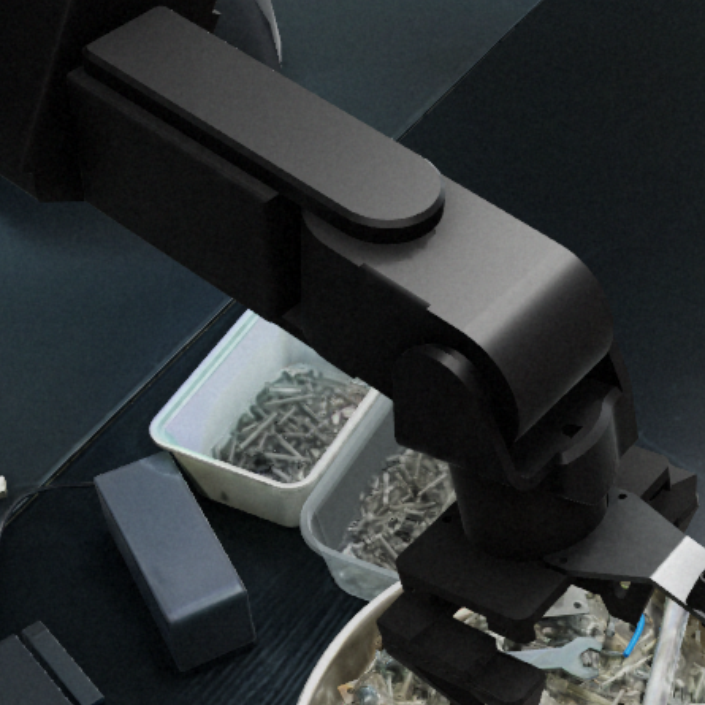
<question>How far is the spot at pixel (368,330) from me, looking through this camera?</question>
<answer>19.9 inches.</answer>
<question>Can you tell if the black power adaptor @ (26,691) is closer to the camera than the spot at pixel (170,503)? Return a boolean.</question>
<answer>True</answer>
<question>From the camera, how far is the dark blue-grey box @ (186,566)?</question>
<answer>32.7 inches.</answer>
<question>How far is the spot at pixel (655,333) beyond the spot at pixel (181,15) as seen from the camera?</question>
<answer>17.1 inches.</answer>
<question>Camera distance of the spot at pixel (434,487)?</question>
<answer>34.8 inches.</answer>
<question>The dark blue-grey box @ (186,566) to the spot at pixel (368,330), how far?</question>
<answer>14.4 inches.</answer>
<question>Is it the case that the spot at pixel (10,682) is closer to the camera than the spot at pixel (650,480)? Return a boolean.</question>
<answer>False</answer>
<question>Straight-line distance, the spot at pixel (10,682) to the black power adaptor @ (26,691)?</question>
<answer>0.4 inches.</answer>
